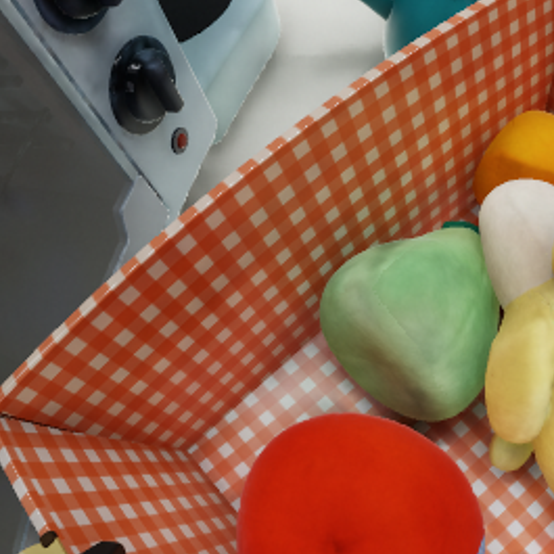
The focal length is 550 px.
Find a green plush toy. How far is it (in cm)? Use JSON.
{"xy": [410, 289], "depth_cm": 16.4}
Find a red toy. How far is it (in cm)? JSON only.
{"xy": [335, 548], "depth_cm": 12.6}
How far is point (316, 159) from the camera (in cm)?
15.9
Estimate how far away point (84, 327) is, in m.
0.14
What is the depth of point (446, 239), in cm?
18.8
